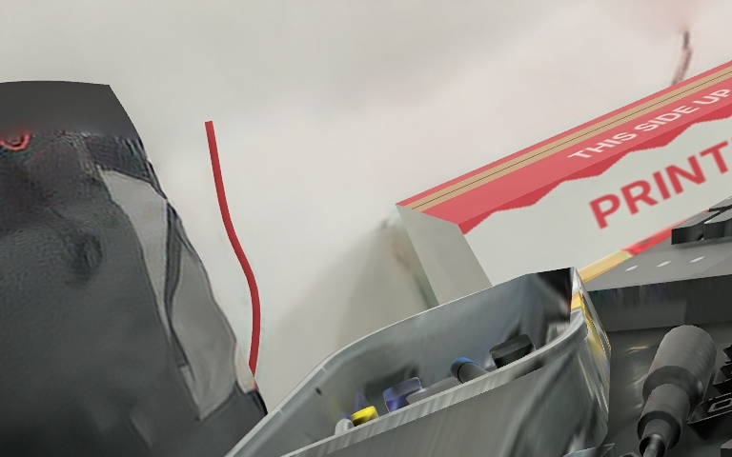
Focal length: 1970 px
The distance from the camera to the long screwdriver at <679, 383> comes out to 0.5 metres.
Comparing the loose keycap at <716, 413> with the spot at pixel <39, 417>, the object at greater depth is the spot at pixel <39, 417>.
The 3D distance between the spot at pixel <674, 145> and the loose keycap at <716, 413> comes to 1.3 metres.
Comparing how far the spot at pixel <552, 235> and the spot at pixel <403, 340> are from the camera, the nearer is the spot at pixel <403, 340>.
